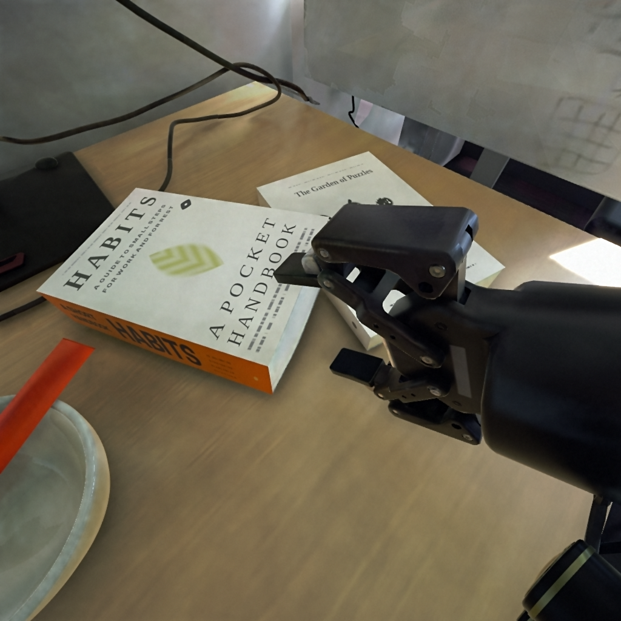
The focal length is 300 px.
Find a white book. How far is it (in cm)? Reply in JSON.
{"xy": [189, 249], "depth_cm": 26.1}
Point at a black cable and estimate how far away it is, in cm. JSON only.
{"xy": [134, 10], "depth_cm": 30.6}
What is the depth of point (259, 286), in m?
0.235
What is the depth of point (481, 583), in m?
0.194
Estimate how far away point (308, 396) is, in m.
0.258
